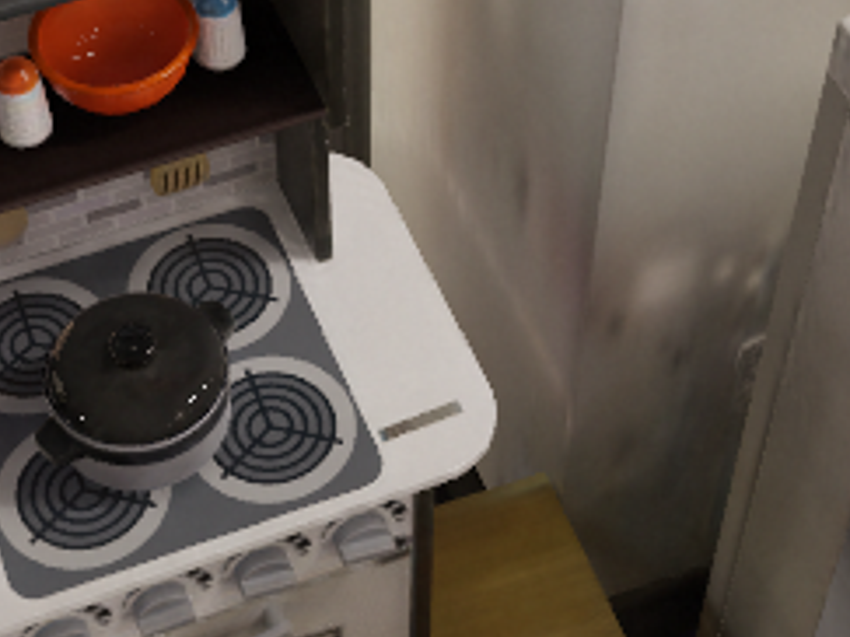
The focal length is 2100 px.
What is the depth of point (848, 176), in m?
1.45
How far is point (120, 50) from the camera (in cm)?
138.7
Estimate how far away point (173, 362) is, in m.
1.38
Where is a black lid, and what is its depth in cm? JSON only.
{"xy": [127, 365], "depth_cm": 137.1}
